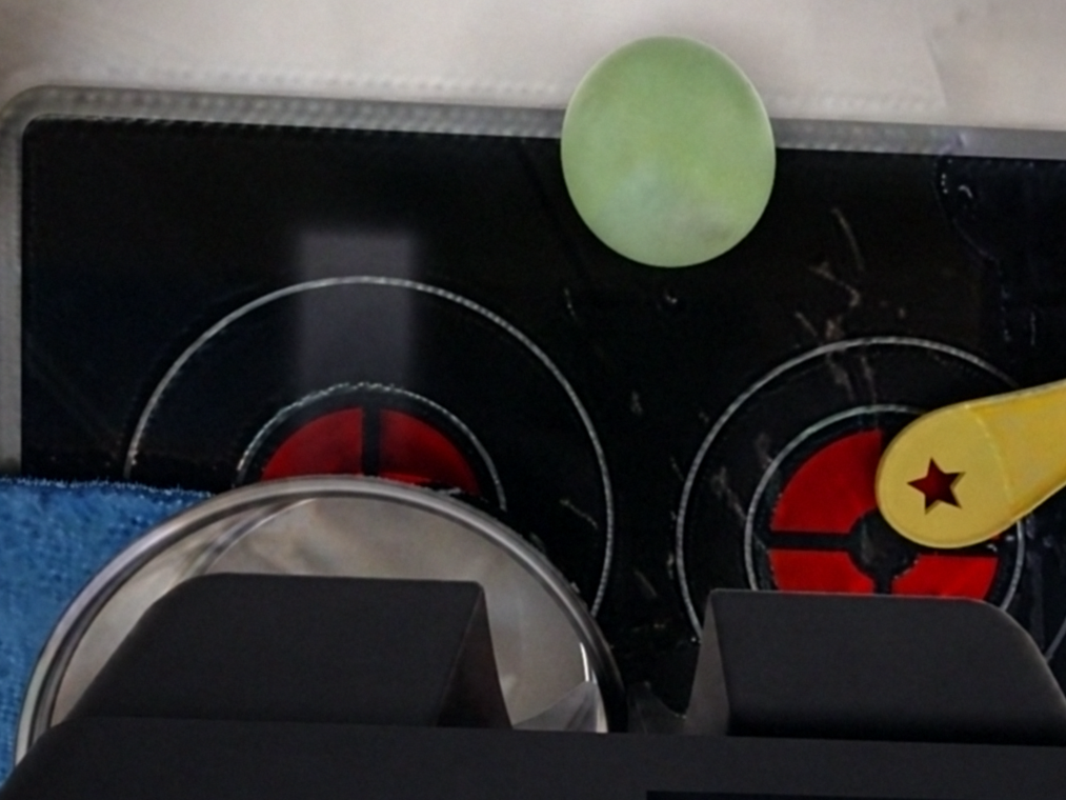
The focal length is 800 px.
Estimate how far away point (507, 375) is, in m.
0.175
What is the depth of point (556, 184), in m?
0.173
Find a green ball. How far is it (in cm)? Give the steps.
Position in the image: (695, 187)
Opposite edges: (630, 41), (704, 261)
Apparent size = √((704 - 630)² + (261 - 41)²) = 232 px
Real size ≈ 4.0 cm
Distance from the camera = focal length · real size / apparent size = 800 · 4.0 / 232 = 13.8 cm
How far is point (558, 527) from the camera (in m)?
0.177
